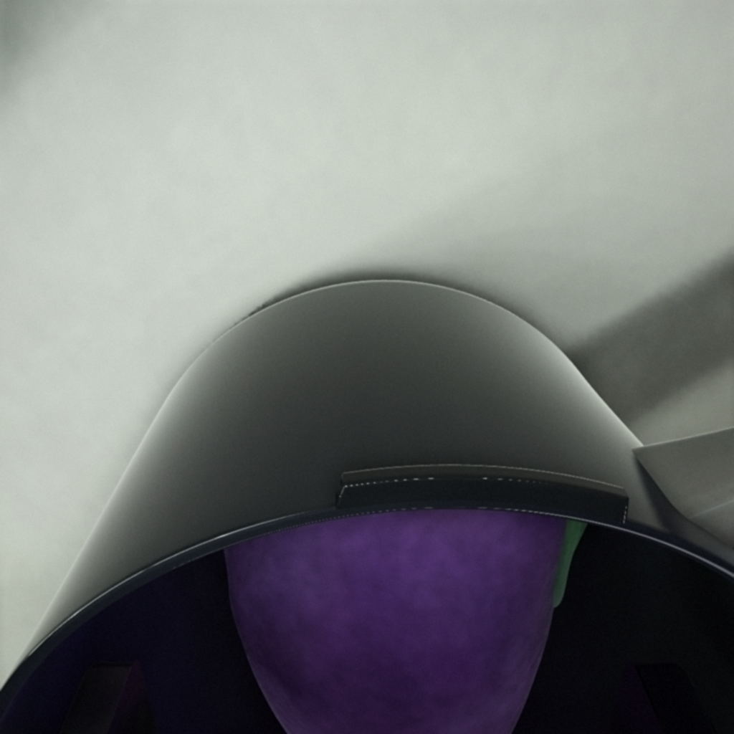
Q: Camera-to-point at <725, 265> range?
A: 139 mm
Q: Tell me how far into the scene the point at <497, 263> sits, measured from the camera.
A: 139 mm
Q: depth of the point at <228, 559>
A: 113 mm
Q: Depth of the point at <341, 273> from the viewer?
A: 141 mm
Q: What is the distance between the camera and the point at <502, 284>?
A: 142 mm
Q: Depth estimate for the point at <577, 302>, please.
A: 143 mm
Q: Work out how far the point at <215, 157> is from the camera's viewpoint.
A: 130 mm
